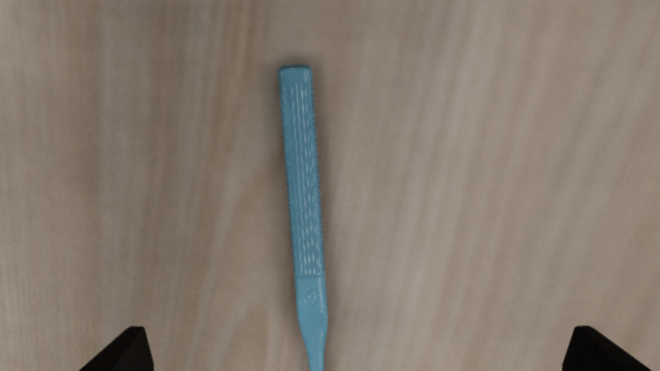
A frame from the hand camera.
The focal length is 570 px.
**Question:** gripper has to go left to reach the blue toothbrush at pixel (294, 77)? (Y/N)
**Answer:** Y

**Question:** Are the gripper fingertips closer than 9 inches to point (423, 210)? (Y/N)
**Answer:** Y

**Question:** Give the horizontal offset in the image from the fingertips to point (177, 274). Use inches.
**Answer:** left: 2.6

